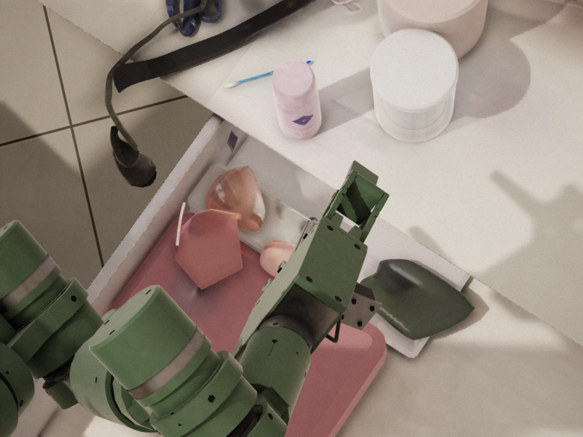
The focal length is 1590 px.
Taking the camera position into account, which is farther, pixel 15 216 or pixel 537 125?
pixel 15 216

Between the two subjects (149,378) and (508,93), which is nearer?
(149,378)

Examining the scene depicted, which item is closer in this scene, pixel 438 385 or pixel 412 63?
pixel 412 63

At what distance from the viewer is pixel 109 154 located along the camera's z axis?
7.211 ft

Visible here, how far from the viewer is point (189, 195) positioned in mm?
1455

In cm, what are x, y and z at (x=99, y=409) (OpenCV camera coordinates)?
(-12.8, 12.8, 106.0)

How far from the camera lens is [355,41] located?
1439mm

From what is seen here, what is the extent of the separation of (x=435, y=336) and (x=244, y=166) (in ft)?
0.77

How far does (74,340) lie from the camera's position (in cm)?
117.5

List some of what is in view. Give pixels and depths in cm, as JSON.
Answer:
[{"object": "dark grey cord", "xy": [164, 23], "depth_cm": 143.1}, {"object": "pale pink cylinder", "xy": [290, 106], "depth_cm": 133.8}, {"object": "black belt", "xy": [246, 29], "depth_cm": 143.9}]

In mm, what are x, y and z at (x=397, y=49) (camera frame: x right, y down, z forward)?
(90, -142, 1339)

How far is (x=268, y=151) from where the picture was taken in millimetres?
1509

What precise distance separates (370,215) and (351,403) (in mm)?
282

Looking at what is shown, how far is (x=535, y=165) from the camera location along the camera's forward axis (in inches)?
54.70

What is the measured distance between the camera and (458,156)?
1.40m

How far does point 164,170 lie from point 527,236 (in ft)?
2.96

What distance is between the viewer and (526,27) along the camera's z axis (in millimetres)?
1431
